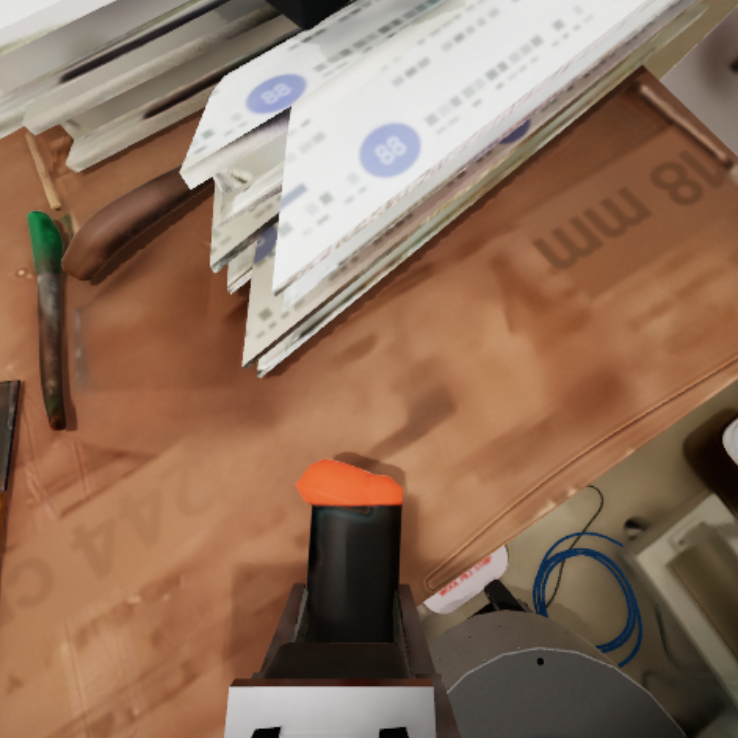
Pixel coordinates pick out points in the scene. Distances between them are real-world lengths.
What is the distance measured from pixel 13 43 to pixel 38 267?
0.354 ft

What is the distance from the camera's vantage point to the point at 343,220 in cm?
13.8

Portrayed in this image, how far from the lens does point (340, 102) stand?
0.145 metres

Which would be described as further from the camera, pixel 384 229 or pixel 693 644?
pixel 693 644

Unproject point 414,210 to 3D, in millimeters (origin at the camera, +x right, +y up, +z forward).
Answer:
(23, 83, 176)

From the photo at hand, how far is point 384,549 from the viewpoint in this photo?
12.4 cm

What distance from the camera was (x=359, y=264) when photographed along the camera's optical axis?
0.551ft

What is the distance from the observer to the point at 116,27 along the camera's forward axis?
0.195 metres

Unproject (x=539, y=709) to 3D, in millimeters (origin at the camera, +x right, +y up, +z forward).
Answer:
(295, -590, 558)

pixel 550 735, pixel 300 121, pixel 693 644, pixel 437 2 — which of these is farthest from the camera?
pixel 693 644

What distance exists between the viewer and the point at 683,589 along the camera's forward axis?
87.4 cm

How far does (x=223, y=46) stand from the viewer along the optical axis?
22.6 centimetres

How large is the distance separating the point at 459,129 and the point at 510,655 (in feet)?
2.558

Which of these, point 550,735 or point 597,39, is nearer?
point 597,39

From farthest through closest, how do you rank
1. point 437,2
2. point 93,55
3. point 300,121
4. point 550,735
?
point 550,735 > point 93,55 > point 437,2 > point 300,121

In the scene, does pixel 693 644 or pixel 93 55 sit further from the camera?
pixel 693 644

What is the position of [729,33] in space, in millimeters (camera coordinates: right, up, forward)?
(260, 243, 254)

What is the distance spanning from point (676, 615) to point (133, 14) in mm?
1450

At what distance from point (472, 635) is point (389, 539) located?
2.424ft

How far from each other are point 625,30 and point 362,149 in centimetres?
19.9

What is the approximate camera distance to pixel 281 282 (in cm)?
13.2

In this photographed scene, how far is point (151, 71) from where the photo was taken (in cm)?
20.2
